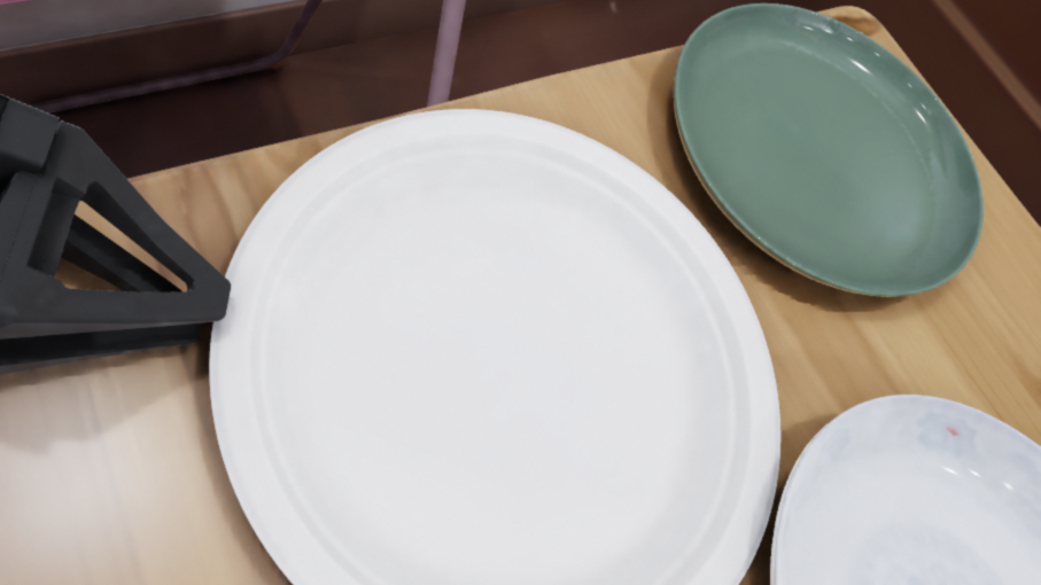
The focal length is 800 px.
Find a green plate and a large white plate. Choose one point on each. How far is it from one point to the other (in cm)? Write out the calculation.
Green plate: pixel (830, 114), depth ≈ 45.1 cm
Large white plate: pixel (433, 433), depth ≈ 31.3 cm
Gap across the image ≈ 26.0 cm
Depth gap = 45.1 - 31.3 = 13.8 cm
Distance = sqrt(gap across the image^2 + depth gap^2) = sqrt(26.0^2 + 13.8^2) = 29.4 cm
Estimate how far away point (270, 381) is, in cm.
29.6
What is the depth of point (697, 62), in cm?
43.7
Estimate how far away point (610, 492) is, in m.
0.320
